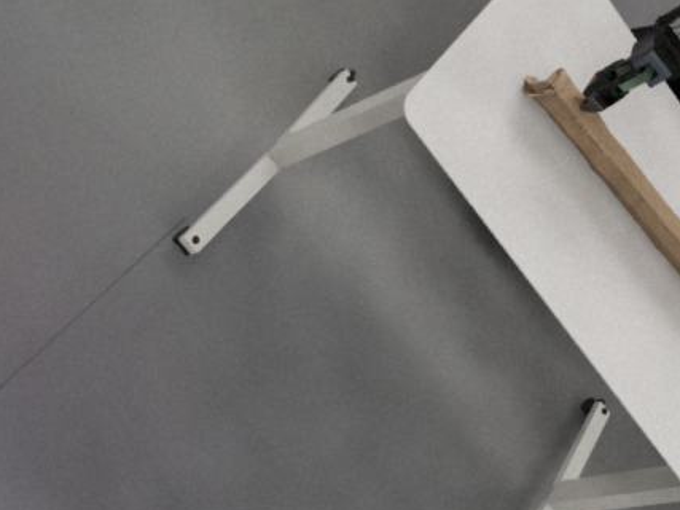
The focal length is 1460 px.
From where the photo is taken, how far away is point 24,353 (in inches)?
106.57

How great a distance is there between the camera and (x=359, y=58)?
10.899ft

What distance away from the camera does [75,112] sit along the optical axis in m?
2.860

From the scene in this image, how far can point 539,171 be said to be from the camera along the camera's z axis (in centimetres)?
246.4

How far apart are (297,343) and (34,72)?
0.761 metres

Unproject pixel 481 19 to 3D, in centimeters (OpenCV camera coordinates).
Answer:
(24.1, -40.0, 245.6)

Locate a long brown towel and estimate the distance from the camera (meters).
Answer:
(562, 104), 2.399 meters

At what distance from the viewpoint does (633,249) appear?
2571 mm

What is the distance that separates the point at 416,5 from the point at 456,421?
98.9cm

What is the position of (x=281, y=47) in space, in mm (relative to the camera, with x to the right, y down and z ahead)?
(-128, -455, 3192)

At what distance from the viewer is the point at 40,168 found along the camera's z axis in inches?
109.98

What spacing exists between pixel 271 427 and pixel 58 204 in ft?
2.029

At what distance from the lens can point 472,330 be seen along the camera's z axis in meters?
3.369

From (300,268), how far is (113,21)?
63.6cm

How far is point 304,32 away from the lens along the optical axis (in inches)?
127.57
